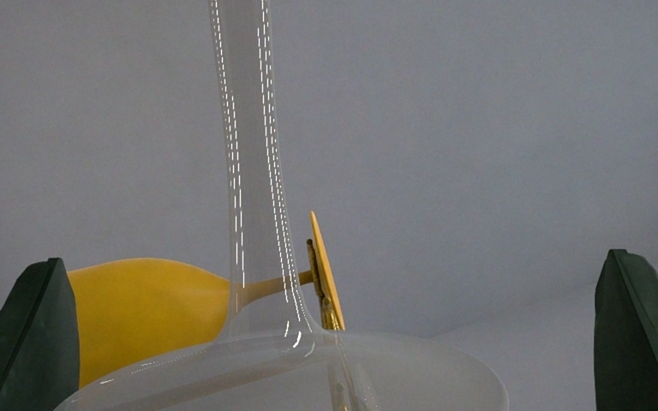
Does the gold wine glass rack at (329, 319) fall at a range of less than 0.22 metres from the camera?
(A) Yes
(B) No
B
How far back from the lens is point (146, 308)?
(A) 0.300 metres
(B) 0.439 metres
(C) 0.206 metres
B
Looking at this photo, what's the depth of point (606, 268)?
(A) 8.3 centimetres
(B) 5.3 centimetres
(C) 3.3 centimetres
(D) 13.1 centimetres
D
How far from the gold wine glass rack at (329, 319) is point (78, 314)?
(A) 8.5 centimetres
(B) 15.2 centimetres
B
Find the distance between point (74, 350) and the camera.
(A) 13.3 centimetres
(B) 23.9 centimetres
A
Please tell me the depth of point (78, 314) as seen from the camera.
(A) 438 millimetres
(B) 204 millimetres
A
